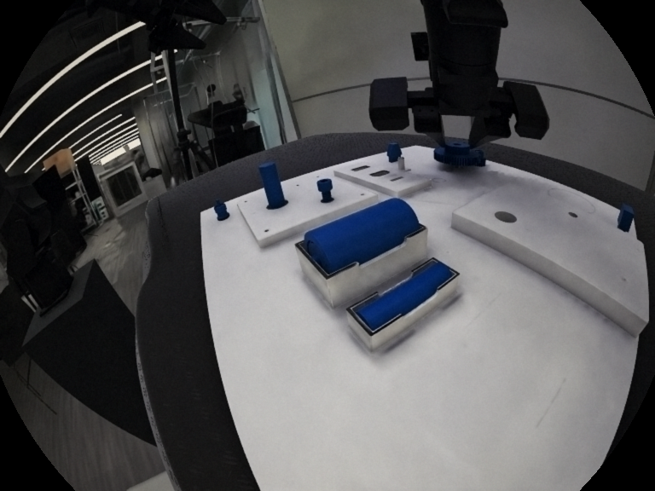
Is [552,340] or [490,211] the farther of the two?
[490,211]

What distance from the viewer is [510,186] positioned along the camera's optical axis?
17.4cm

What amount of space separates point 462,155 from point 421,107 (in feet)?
0.294

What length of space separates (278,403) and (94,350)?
0.312 m

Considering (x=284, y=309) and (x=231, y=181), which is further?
(x=231, y=181)

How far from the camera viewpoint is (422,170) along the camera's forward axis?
274 millimetres

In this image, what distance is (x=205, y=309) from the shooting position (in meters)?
0.138

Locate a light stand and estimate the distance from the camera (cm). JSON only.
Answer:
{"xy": [181, 147], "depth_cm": 64.5}

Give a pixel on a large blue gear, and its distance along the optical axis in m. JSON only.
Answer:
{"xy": [449, 157], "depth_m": 0.247}

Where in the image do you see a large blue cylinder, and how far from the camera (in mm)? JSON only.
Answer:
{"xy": [385, 229], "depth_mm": 119}

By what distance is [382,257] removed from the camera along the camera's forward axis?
11.8 cm

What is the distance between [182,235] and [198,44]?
31.5 centimetres

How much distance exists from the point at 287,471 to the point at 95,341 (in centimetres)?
31.4

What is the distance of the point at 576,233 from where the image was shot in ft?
0.335

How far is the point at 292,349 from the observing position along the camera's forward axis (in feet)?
0.326

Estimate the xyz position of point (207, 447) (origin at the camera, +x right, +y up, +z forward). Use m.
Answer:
(-0.048, -0.081, 0.065)

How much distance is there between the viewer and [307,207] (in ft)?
0.676

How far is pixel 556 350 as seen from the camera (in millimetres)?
64

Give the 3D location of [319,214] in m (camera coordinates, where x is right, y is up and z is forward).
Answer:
(-0.006, 0.025, 0.190)

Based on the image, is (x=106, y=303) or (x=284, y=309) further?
(x=106, y=303)
